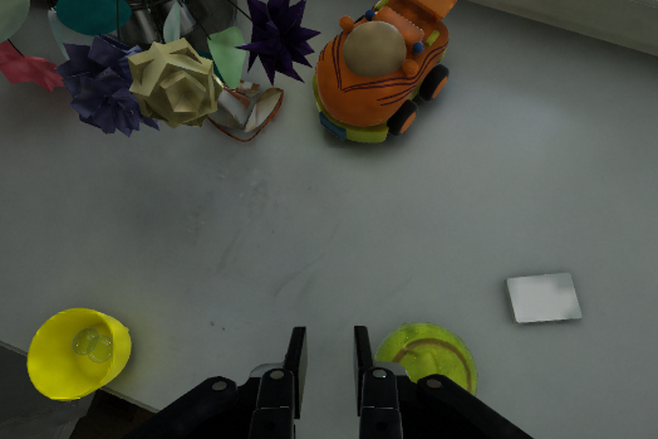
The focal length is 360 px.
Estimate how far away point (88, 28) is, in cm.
23.0
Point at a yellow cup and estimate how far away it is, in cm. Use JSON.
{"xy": [59, 371], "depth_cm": 25.4}
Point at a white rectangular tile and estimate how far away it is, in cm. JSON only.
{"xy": [543, 296], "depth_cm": 27.1}
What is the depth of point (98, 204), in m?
0.298
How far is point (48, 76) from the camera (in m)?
0.292
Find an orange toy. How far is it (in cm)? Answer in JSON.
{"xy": [387, 77], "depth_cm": 25.7}
